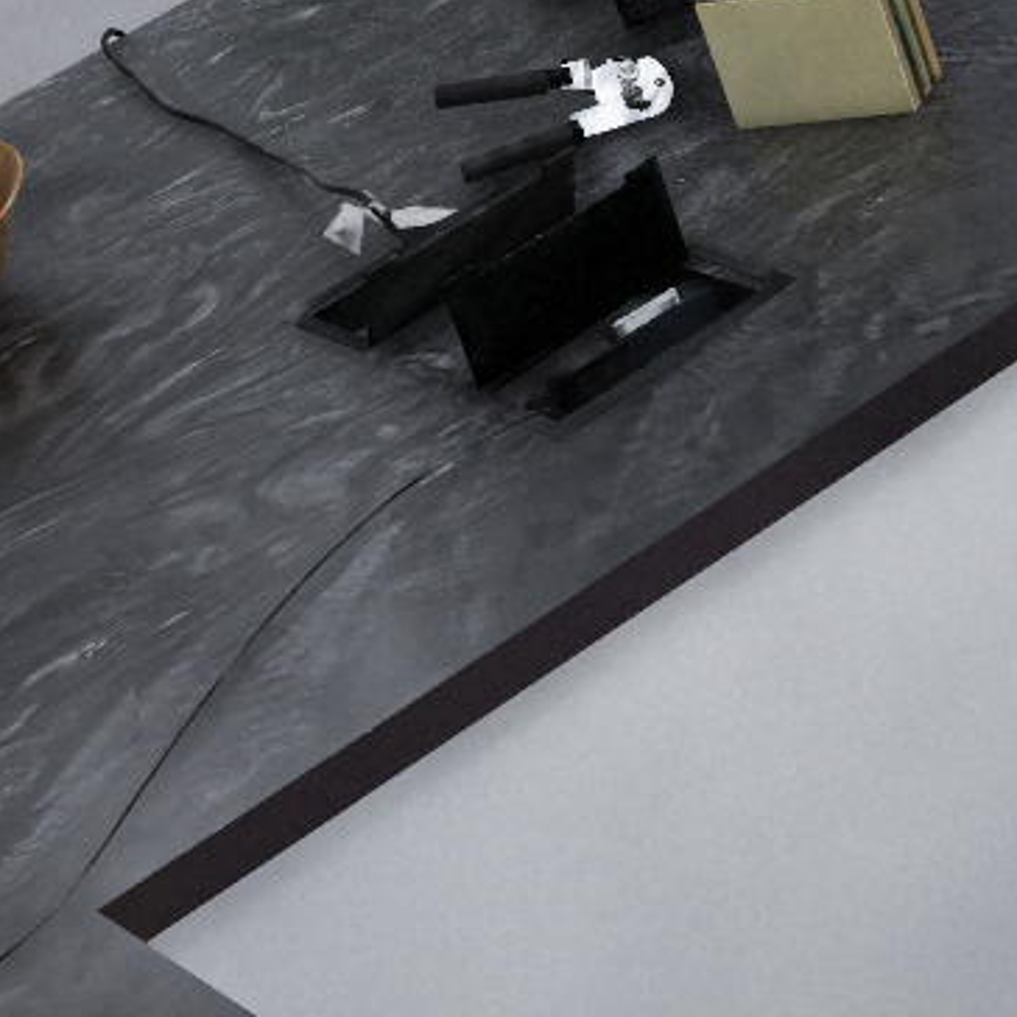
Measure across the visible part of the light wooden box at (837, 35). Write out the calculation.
Real size ≈ 16.9 cm
Endpoints: (710, 50), (927, 26)
Apparent size = sqrt((927 - 710)^2 + (50 - 26)^2) = 218 px
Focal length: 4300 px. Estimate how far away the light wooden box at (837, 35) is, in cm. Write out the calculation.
Distance from the camera = focal length * real size / apparent size = 4300 * 16.9 / 218 = 333.3 cm
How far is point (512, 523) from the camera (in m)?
2.893
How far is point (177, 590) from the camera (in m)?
2.973
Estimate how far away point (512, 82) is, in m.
3.424
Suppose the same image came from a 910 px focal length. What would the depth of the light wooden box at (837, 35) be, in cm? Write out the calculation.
Distance from the camera = focal length * real size / apparent size = 910 * 16.9 / 218 = 70.5 cm
